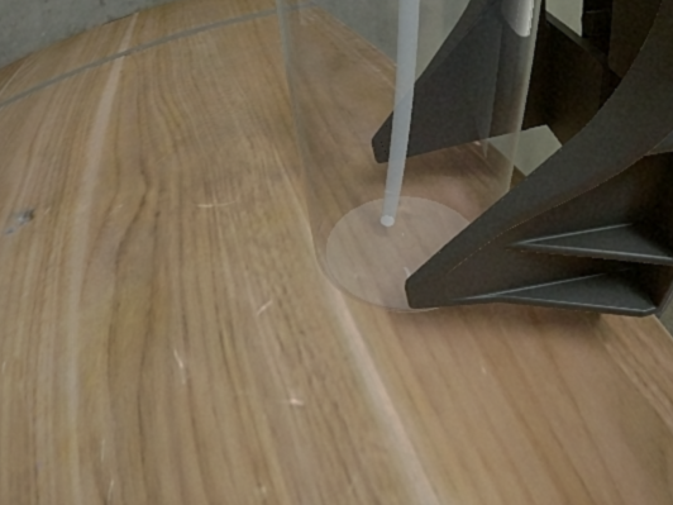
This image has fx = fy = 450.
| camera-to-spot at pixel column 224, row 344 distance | 15.3 cm |
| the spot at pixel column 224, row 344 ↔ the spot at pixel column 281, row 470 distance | 5.0 cm |
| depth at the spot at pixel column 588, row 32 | 13.1 cm |
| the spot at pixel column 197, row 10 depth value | 50.1 cm |
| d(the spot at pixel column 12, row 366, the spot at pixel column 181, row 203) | 11.1 cm |
